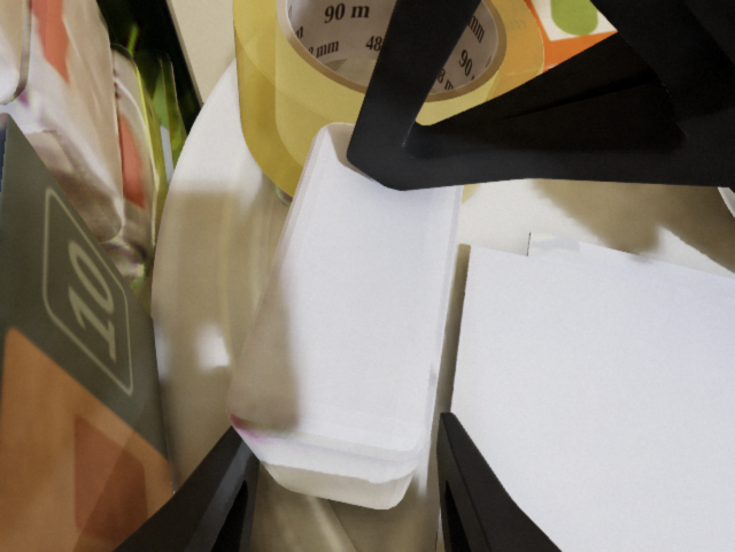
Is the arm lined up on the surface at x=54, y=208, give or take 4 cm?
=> nope
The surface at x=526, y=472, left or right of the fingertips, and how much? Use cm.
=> Looks like 5.0 cm right.
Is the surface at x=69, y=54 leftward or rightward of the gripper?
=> Left, judging by the image.
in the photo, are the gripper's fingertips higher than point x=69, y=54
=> Nope.
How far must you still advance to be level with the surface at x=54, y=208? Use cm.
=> Around 1.4 cm to go.
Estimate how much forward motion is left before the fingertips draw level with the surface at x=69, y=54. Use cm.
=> 8.3 cm ahead.
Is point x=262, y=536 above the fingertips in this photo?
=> Nope.
